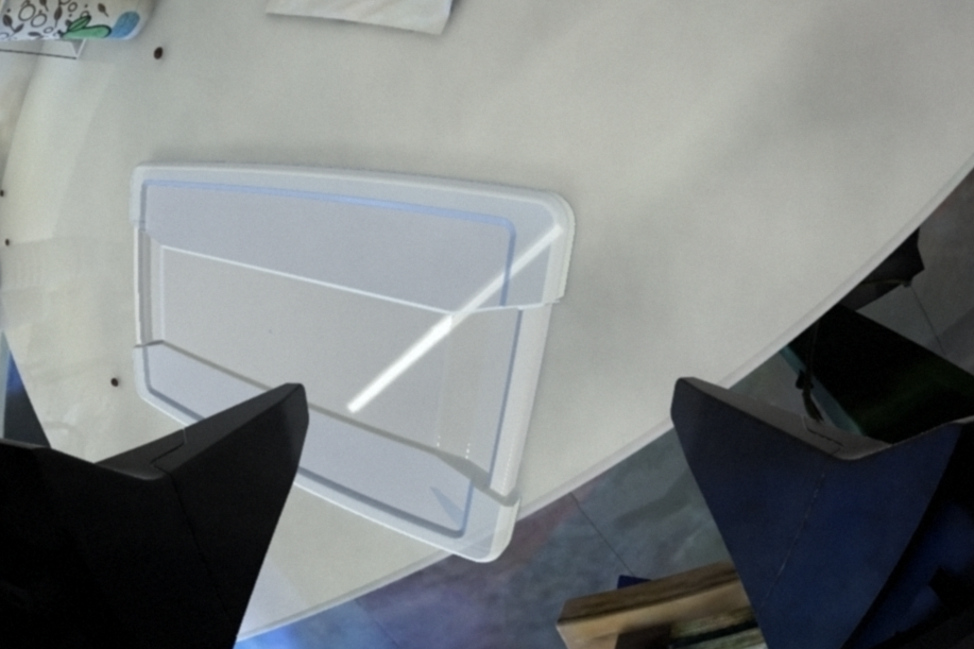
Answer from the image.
(1) Are the gripper and the surface at [582, 36] aligned to within 2 inches? (Y/N)
Solution: N.
(2) What is the projected distance from the fingertips to the surface at [582, 36] along the approach direction? Roughly is fine.
Solution: That'd be 3 inches.
(3) 14 inches forward along the gripper axis — would that still leave it short of the surface at [271, 126]? (Y/N)
Solution: N.
(4) For the surface at [271, 126], what's the left/right correction for the gripper? Roughly is fine.
Solution: Probably 4 inches left.
